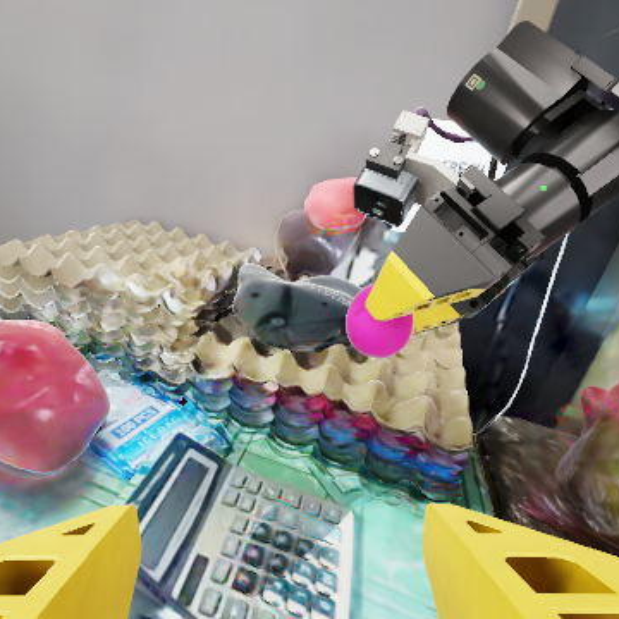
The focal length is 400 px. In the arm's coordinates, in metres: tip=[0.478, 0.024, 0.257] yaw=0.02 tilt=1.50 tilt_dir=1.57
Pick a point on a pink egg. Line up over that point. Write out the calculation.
Pink egg: pixel (380, 341)
Spot straight below the gripper: below the image
Gap right in the image ≈ 0.070 m
Gap up in the image ≈ 0.164 m
Image right, in the arm's axes = (cos(yaw), sin(yaw)) = (cos(0.02), sin(0.02)) = (1.000, 0.020)
Image up, in the arm's axes = (-sin(yaw), cos(yaw)) = (-0.020, 1.000)
Move = gap right × image right + gap up × image up = 0.070 × (1.000, 0.020) + 0.164 × (-0.020, 1.000) = (0.067, 0.165) m
Goal = tip + move = (0.478, 0.024) + (0.067, 0.165) = (0.545, 0.189) m
Length of the move = √(0.067² + 0.165²) = 0.178 m
Already lined up (within 0.02 m)? 0.178 ≥ 0.02, so no
